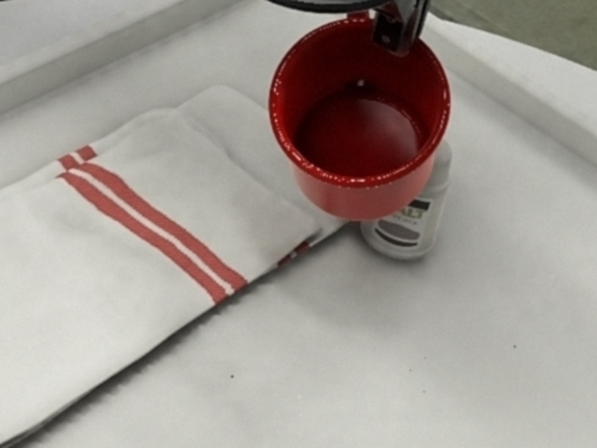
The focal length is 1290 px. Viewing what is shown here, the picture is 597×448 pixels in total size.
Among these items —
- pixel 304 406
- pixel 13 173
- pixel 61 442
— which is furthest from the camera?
pixel 13 173

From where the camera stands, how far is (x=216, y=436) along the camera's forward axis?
25.45 inches

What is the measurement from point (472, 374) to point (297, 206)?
14.1cm

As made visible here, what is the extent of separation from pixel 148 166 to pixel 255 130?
86 mm

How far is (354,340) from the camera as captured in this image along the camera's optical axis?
0.71m

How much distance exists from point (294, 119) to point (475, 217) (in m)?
0.15

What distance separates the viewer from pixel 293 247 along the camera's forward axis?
73.5 centimetres

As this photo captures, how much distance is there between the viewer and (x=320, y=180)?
0.64 metres

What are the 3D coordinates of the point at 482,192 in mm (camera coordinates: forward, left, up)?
(817, -116, 20)

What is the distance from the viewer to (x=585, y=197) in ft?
2.73

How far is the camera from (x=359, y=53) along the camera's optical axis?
690 millimetres

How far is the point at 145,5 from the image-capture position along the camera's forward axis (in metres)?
0.85

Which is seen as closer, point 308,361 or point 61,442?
point 61,442

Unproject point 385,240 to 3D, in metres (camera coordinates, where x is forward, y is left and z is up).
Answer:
(0.754, -0.051, -0.009)

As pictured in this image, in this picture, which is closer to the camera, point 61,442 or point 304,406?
point 61,442

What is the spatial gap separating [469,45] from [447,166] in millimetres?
185

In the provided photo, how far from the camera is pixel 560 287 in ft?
2.52
